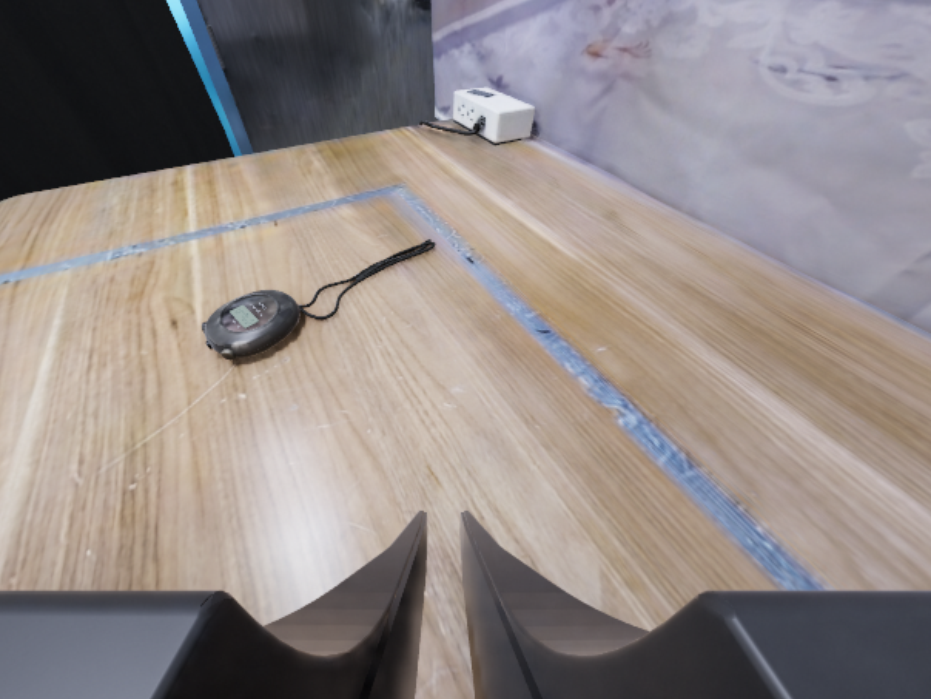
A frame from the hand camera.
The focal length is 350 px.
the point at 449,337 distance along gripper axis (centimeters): 17.6
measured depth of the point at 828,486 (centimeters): 20.4
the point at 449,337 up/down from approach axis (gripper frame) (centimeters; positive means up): -2.3
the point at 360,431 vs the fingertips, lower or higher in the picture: higher
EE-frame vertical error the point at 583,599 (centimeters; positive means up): -8.1
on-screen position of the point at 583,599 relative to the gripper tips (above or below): below
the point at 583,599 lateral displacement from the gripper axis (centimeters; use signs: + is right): 6.7
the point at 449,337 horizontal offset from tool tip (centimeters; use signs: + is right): 0.6
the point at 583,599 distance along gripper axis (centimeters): 1.5
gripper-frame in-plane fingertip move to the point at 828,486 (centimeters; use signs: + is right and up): [22.3, -6.2]
